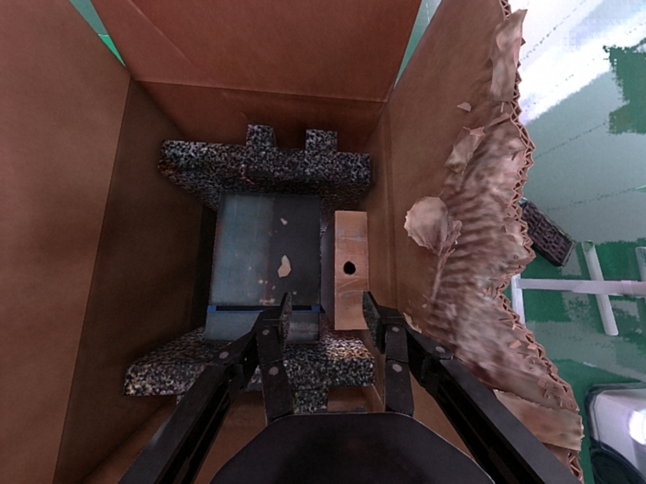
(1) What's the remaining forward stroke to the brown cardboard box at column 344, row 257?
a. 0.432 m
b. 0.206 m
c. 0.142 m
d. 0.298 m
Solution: c
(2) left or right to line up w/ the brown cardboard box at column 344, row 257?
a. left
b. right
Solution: b
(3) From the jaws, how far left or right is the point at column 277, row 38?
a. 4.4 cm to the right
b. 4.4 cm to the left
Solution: b
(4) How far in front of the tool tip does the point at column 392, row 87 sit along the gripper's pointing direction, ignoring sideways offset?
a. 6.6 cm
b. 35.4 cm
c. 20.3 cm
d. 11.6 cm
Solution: d
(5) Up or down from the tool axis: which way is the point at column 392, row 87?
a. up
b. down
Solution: a
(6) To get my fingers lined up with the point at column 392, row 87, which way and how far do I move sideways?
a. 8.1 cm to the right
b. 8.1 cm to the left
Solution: a
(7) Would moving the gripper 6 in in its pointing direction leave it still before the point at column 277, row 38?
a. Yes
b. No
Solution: b
